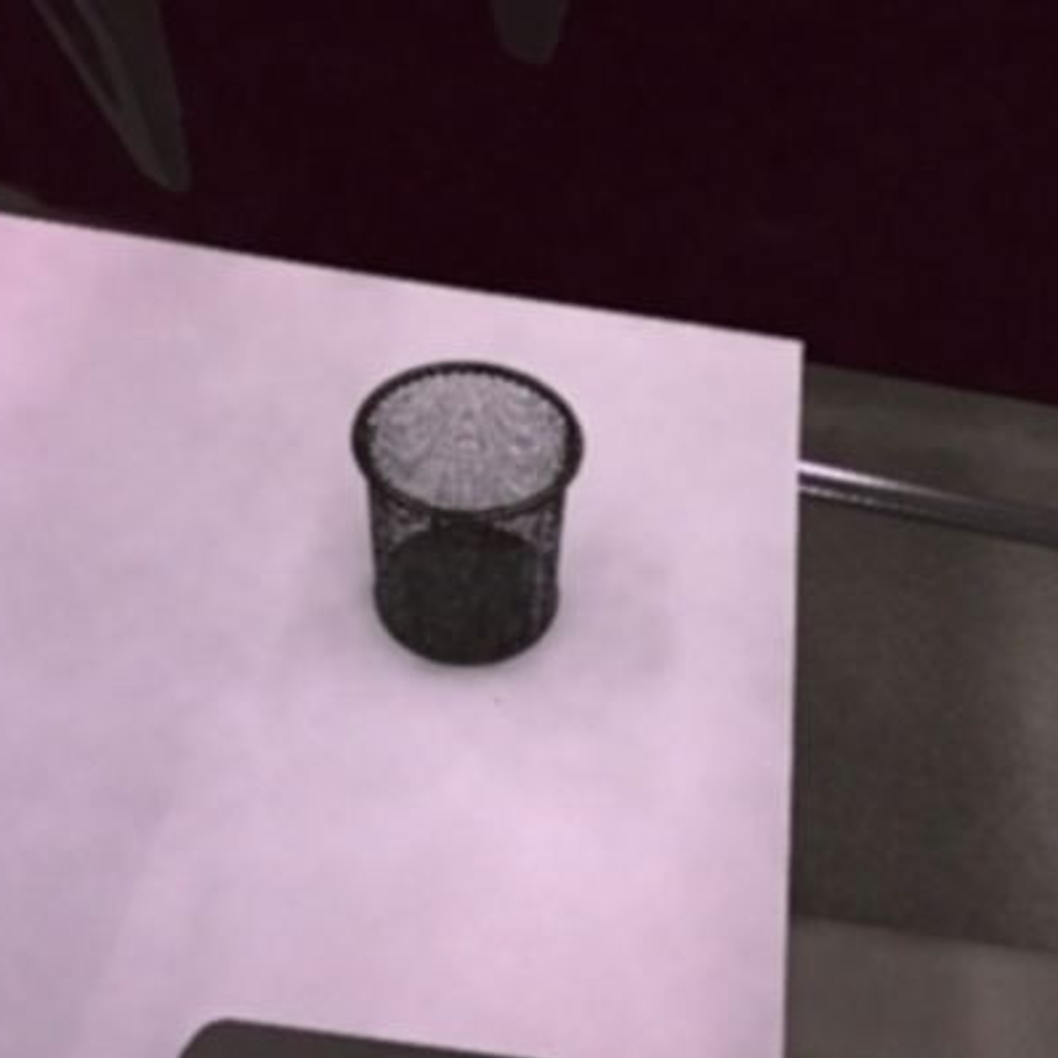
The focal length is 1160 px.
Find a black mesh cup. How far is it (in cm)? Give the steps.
Location: (471, 644)
Edges: (467, 361), (467, 667)
Span in pixels = 667 − 361 = 306 px
True span ≈ 13.0 cm
Depth = focal length × true span / span in pixels = 1160 × 13.0 / 306 = 49.3 cm
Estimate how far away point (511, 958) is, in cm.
43.8
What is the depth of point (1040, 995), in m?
0.931
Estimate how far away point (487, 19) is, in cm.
123.9
